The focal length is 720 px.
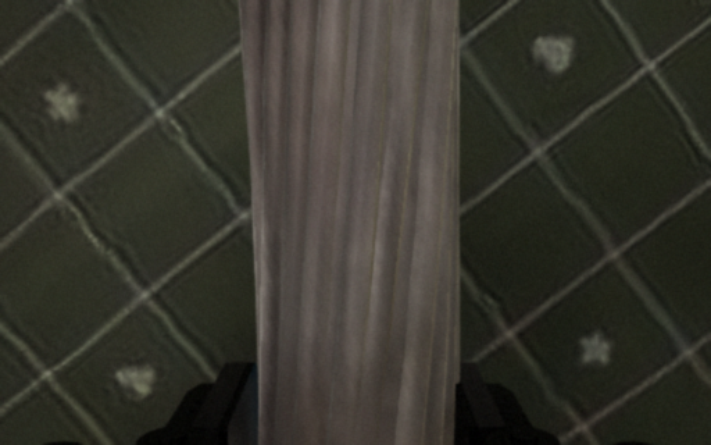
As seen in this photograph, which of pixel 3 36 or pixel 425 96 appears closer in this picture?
pixel 425 96

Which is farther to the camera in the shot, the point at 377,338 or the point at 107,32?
the point at 107,32

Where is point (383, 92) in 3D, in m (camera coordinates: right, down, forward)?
(0.005, -0.023, 0.125)

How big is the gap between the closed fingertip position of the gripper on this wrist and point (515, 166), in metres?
0.134

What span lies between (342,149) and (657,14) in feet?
0.587

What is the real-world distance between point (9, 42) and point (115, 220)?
0.074 meters

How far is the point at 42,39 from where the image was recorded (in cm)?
25.7

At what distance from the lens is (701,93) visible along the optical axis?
0.849 feet

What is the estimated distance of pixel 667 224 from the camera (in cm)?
26.6

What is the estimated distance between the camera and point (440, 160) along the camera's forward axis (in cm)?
13.0

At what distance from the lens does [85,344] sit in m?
0.275

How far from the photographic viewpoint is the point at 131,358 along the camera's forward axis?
0.907 ft

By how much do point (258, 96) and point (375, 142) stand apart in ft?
0.085

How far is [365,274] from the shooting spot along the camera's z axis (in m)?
0.128

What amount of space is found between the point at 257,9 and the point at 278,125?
0.072 feet

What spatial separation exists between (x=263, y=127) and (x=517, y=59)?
150mm

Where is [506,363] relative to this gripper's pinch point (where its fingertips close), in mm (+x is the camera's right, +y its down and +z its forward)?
(59, 12, 113)

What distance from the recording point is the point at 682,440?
27.8 centimetres

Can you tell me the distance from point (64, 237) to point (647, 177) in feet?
0.712

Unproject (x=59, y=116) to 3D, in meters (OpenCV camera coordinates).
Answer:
(-0.108, -0.039, 0.260)

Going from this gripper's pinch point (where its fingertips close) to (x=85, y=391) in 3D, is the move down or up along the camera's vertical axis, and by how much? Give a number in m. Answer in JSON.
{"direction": "down", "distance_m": 0.023}

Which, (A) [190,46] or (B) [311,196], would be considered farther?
(A) [190,46]

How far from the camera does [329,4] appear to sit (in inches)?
4.85

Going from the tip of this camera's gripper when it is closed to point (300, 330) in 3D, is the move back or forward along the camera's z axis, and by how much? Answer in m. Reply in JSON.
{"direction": "back", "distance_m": 0.028}

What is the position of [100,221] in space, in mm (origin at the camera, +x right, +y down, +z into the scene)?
(-95, 0, 266)
